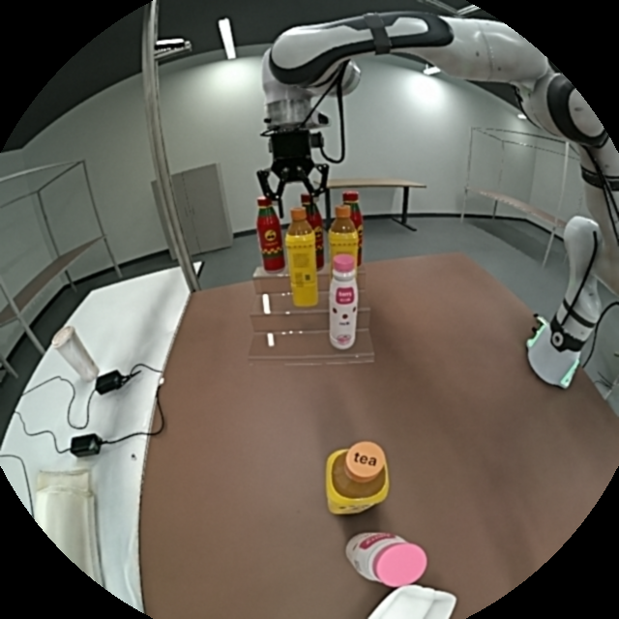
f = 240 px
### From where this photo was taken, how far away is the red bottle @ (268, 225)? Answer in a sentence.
It's 51.5 cm away.

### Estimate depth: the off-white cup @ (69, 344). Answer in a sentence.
It's roughly 40.1 cm from the lens.

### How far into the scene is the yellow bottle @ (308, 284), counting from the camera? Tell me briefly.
52.6 cm, roughly.

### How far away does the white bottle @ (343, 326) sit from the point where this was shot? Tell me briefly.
About 48.3 cm from the camera.

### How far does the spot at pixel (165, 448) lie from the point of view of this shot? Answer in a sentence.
That's 35.8 cm.

